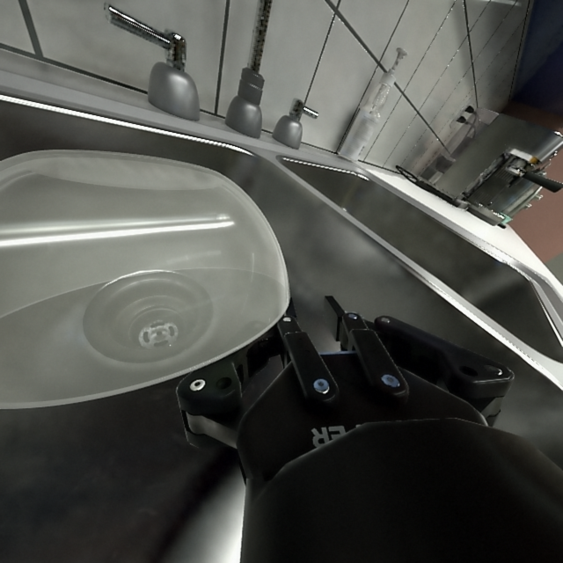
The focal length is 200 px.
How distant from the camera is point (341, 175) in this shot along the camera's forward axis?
48.4cm

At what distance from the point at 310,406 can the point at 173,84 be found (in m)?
0.32

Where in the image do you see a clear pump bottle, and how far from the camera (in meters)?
[372, 109], 0.500 meters

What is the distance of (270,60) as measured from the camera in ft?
1.11

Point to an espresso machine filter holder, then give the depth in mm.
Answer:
[522, 167], 718 mm

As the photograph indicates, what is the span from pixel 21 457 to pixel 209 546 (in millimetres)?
119

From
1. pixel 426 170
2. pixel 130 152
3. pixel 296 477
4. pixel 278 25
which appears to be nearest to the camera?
pixel 296 477

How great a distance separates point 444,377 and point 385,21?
70.1 centimetres

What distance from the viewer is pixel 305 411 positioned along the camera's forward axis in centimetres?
6.7

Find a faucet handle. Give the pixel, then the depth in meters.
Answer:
(178, 54), 0.208 meters

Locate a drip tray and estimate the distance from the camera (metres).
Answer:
[484,211], 0.885 metres

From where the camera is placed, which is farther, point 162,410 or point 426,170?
point 426,170

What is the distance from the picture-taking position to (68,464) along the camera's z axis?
11.7 cm

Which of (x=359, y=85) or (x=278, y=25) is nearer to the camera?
(x=278, y=25)

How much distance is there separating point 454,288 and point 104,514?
24.60 inches

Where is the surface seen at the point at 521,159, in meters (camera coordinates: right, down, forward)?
(0.872, -0.443, 0.717)

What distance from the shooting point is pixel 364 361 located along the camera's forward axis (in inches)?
3.22

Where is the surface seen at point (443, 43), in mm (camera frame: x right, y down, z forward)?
(478, -701, 581)

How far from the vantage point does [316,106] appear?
0.46 meters

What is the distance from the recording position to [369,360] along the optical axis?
81 millimetres

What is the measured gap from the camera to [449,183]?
0.84 meters
